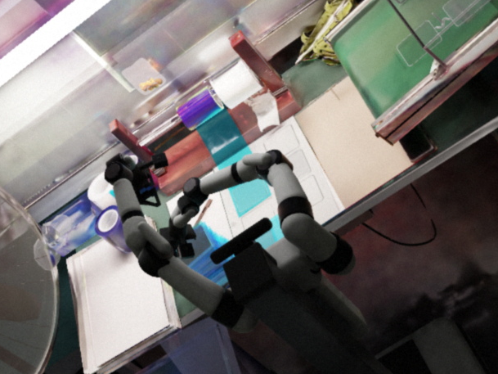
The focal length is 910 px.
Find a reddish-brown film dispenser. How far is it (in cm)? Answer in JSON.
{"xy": [240, 125], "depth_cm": 308.0}
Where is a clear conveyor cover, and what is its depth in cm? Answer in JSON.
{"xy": [439, 12], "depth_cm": 241.3}
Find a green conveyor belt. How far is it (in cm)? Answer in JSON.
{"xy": [379, 67], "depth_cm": 267.4}
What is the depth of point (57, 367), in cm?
423.7
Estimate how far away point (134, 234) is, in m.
2.355
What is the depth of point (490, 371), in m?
2.872
